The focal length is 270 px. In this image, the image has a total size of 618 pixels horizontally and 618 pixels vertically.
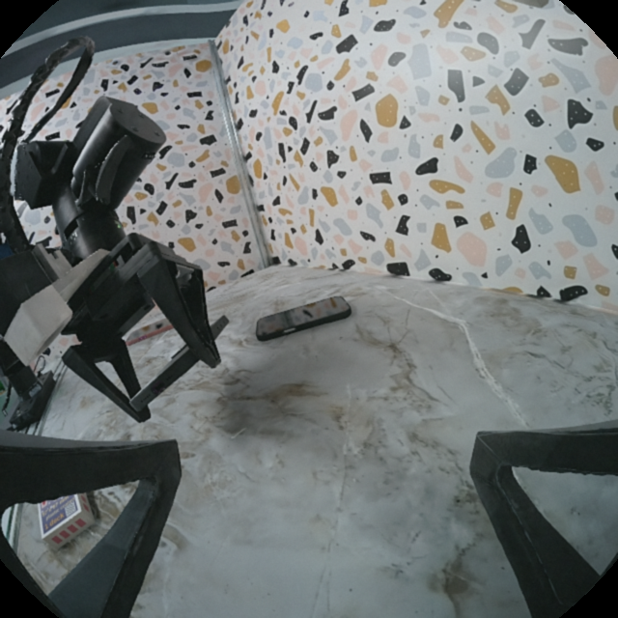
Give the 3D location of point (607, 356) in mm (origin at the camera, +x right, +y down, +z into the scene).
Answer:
(318, 51, 162)

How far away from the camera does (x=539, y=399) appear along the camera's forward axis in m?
0.168

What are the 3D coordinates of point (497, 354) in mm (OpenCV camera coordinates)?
(199, 48, 239)

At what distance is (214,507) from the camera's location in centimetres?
16.1

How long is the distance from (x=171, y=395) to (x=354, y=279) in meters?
0.422

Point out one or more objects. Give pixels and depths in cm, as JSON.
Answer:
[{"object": "phone", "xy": [307, 312], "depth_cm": 43.8}]

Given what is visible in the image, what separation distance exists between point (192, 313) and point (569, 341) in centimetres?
38.4

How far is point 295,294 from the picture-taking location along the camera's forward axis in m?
0.571

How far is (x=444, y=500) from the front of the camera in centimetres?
13.0

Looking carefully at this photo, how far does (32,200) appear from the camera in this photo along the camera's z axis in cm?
13.5

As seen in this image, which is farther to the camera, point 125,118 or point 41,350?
point 125,118

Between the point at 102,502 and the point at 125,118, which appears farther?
the point at 102,502

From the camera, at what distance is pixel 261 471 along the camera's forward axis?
19.0 centimetres

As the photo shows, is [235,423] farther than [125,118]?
Yes

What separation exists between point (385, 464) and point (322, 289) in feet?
1.382

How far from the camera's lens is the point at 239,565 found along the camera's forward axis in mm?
115

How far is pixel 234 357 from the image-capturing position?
37.6 cm

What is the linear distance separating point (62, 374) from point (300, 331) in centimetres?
60.9
